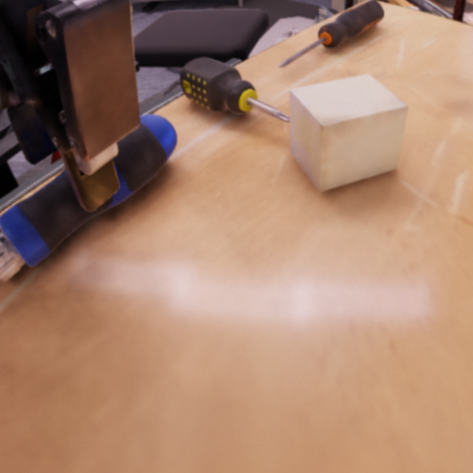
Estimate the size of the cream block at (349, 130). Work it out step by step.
True span: about 5.9 cm
Edge pixels: (339, 79), (359, 179)
Apparent span = sqrt((359 - 339)^2 + (179 - 79)^2) = 102 px
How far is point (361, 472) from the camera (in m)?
0.121
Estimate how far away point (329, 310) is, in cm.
17.3
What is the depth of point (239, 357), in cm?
16.0
